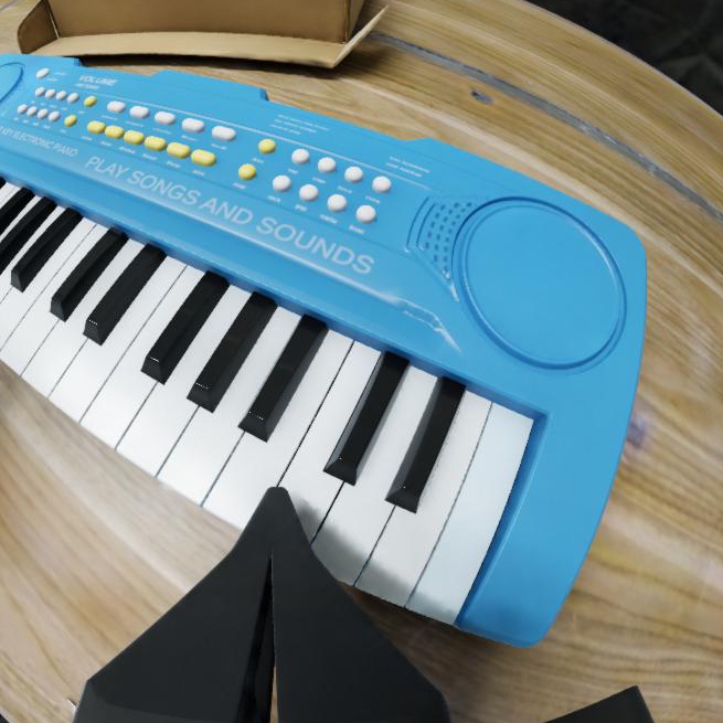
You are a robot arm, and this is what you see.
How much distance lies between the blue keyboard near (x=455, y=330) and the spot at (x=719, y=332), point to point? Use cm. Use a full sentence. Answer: The direct distance between the blue keyboard near (x=455, y=330) and the spot at (x=719, y=332) works out to 21.4 centimeters.
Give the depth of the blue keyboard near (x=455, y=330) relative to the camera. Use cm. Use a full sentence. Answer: The estimated depth of the blue keyboard near (x=455, y=330) from the camera is 13.4 centimeters.
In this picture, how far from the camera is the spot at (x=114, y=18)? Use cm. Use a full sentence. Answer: The picture puts the spot at (x=114, y=18) at a depth of 24.3 centimeters.
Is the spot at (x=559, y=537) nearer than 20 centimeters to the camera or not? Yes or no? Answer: yes
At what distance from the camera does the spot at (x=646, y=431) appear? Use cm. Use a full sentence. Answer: Seen from the camera, the spot at (x=646, y=431) lies at a depth of 18.4 centimeters.
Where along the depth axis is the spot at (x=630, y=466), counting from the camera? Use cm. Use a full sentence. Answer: The camera is separated from the spot at (x=630, y=466) by 17.6 centimeters.
